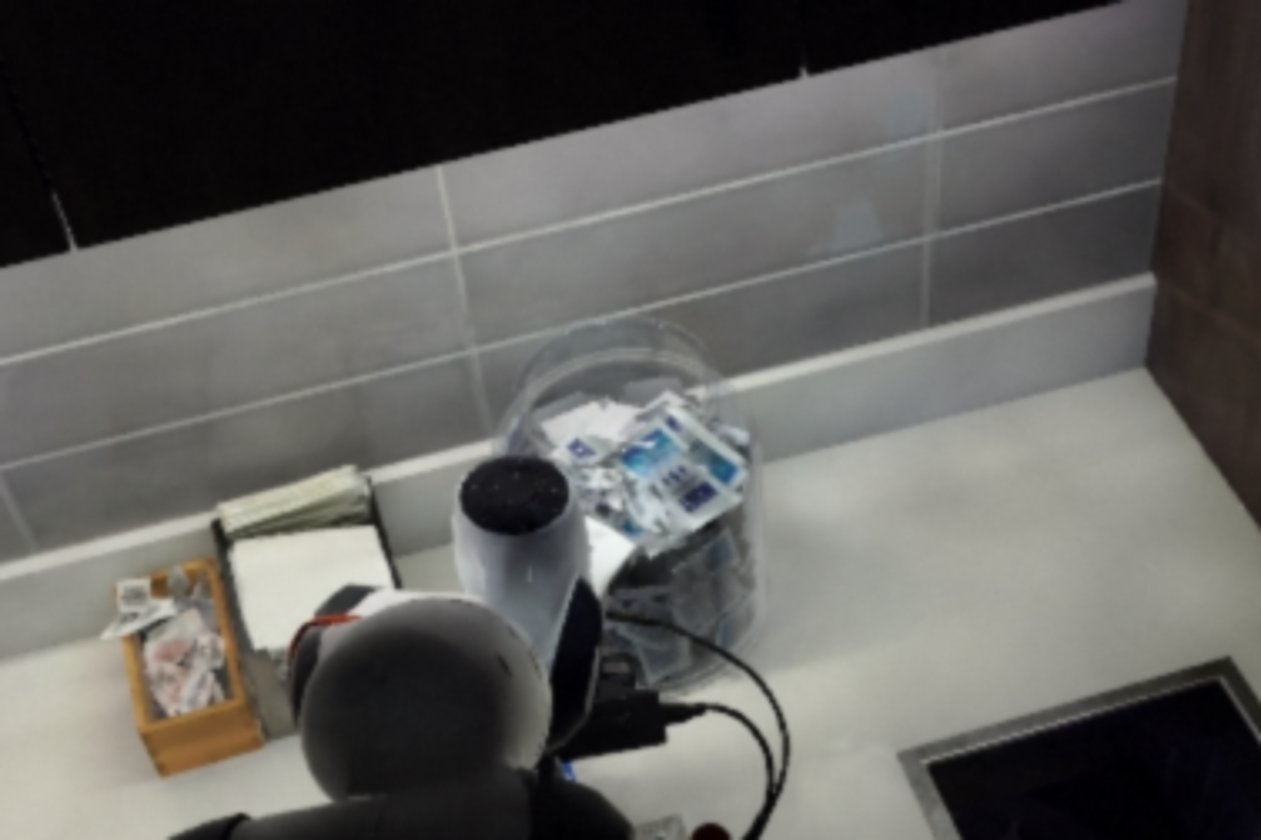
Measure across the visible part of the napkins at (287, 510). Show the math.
Physical size: about 12.7 cm
Edges: (221, 523), (370, 494)
Size in pixels = sqrt((370 - 221)^2 + (523 - 494)^2) = 152 px
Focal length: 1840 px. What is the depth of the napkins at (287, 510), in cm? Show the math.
Distance = focal length * physical size / size in pixels = 1840 * 12.7 / 152 = 153.7 cm
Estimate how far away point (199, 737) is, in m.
1.504
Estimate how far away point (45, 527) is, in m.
1.561
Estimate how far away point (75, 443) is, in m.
1.505
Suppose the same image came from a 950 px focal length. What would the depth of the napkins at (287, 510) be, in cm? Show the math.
Distance = focal length * physical size / size in pixels = 950 * 12.7 / 152 = 79.4 cm
